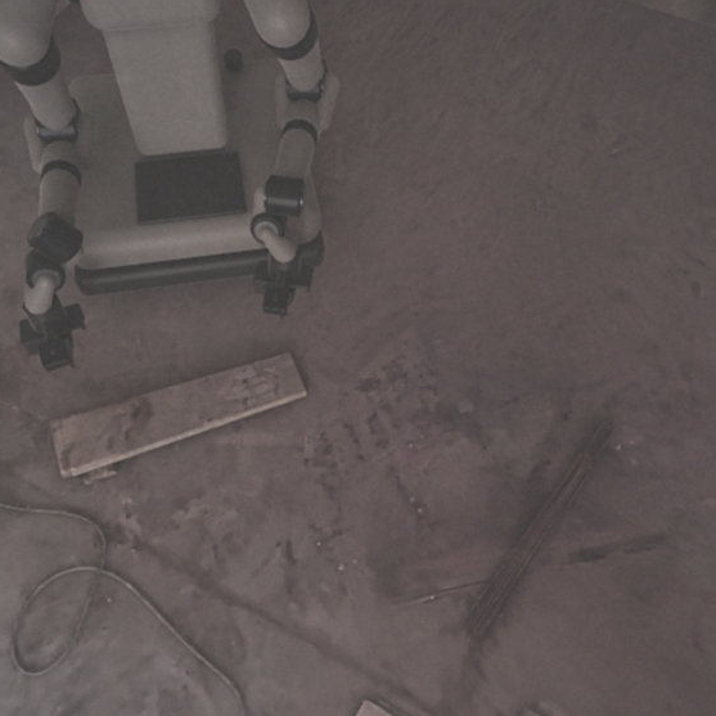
Measured from the camera, the farther of the spot at pixel (133, 32) and the spot at pixel (148, 409) is the spot at pixel (148, 409).
Measured from the camera, the farther of the spot at pixel (41, 287) and the long dark grooved strip at (559, 500) is the long dark grooved strip at (559, 500).
Measured from the camera, the farther of the spot at pixel (185, 134) and the spot at pixel (129, 25) is the spot at pixel (185, 134).
In the real scene, the long dark grooved strip at (559, 500) and the flat rectangular slab at (171, 413) are separated by 0.7 metres, point to point.
The camera is separated from the flat rectangular slab at (171, 413) by 1.2 metres.
The distance from the camera to the spot at pixel (247, 142) is 1.3 metres.
From the viewpoint of this photo, the spot at pixel (546, 501) is 1.2 metres away.
The spot at pixel (129, 25) and the spot at pixel (247, 142) sit about 0.4 metres from each other.
